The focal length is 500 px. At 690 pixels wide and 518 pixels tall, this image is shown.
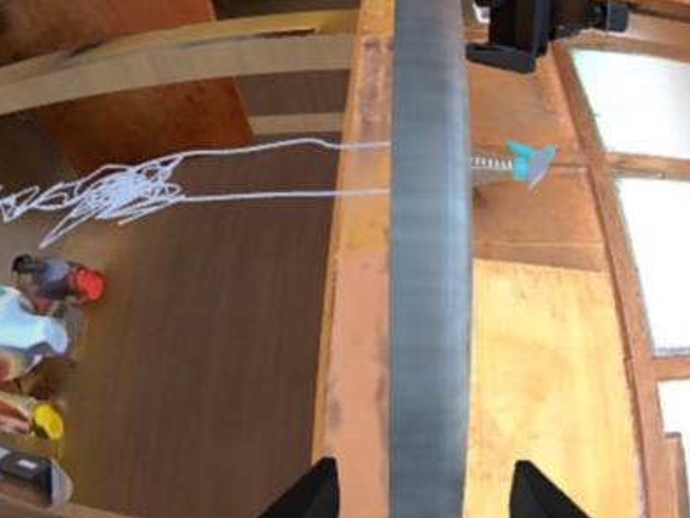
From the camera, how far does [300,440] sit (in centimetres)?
60.6

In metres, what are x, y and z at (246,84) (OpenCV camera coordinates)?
(-0.169, -0.290, 0.803)

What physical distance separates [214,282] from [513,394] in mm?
450

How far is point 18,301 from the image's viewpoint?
509 millimetres

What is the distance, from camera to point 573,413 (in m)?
0.56

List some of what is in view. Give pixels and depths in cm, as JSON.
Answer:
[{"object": "clear spray bottle", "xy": [501, 170], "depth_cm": 63.7}, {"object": "yellow-capped bottle", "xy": [7, 417], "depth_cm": 53.1}, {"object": "white string", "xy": [119, 198], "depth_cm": 20.6}]

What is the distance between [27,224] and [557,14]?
0.78 meters

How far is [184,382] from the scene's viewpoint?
663 mm

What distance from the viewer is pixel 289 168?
82.8cm

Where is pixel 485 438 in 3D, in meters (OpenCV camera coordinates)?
(0.161, 0.209, 0.543)

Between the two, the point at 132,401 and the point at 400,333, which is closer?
the point at 400,333

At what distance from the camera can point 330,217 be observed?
76.8 centimetres

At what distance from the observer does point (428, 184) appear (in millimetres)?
71

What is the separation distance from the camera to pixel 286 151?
33.43 inches

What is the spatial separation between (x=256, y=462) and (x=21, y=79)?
0.50 m

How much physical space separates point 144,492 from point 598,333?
652 mm

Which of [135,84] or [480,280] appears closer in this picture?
[135,84]
